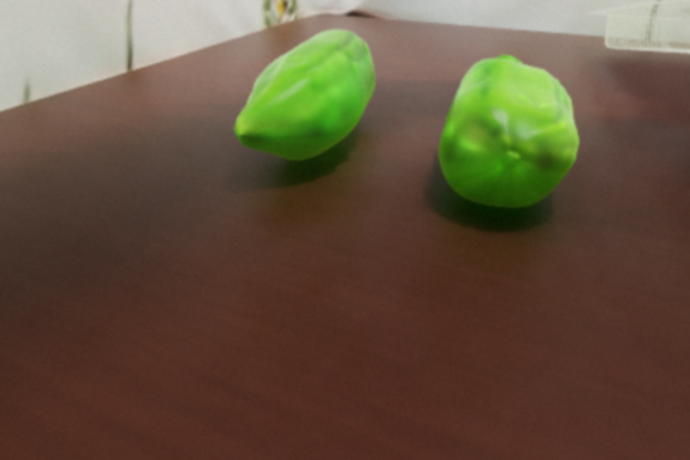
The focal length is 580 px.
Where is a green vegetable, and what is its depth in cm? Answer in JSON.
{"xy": [304, 84], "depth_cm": 22.9}
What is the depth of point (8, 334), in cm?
15.4
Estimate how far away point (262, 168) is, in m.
0.26
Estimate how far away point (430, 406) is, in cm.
13.1
